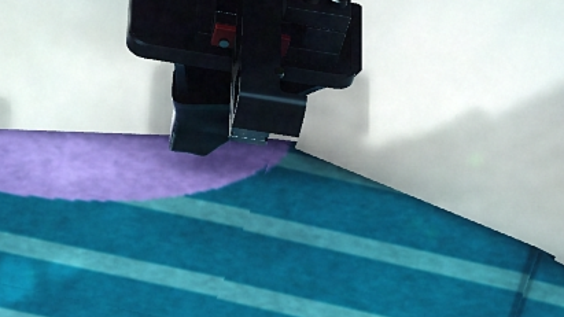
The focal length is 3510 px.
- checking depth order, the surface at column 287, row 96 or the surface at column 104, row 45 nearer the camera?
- The surface at column 287, row 96.
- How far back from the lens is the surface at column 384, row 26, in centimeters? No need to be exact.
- 105 cm.
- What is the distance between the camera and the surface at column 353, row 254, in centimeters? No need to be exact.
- 98 cm.
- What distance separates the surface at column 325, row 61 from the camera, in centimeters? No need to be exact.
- 91 cm.
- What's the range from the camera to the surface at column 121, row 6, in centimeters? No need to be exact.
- 105 cm.
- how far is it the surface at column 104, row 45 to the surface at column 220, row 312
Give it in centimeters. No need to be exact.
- 11 cm.
